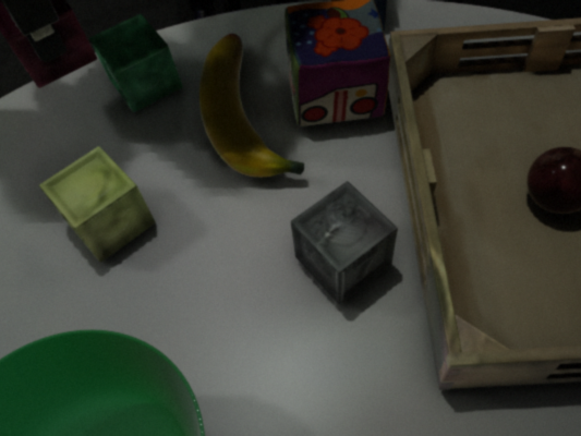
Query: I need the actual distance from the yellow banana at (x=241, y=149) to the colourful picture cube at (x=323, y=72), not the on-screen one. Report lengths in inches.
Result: about 3.6 in
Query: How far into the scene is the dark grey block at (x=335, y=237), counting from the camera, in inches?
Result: about 15.5 in
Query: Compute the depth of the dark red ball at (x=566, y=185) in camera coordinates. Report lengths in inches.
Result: about 16.1 in
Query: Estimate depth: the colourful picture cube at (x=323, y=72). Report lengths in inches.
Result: about 17.9 in
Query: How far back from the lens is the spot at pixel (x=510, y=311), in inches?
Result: about 15.9 in
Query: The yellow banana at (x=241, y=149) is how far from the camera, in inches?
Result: about 18.4 in
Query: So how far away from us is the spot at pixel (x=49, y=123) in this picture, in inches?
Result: about 21.3 in
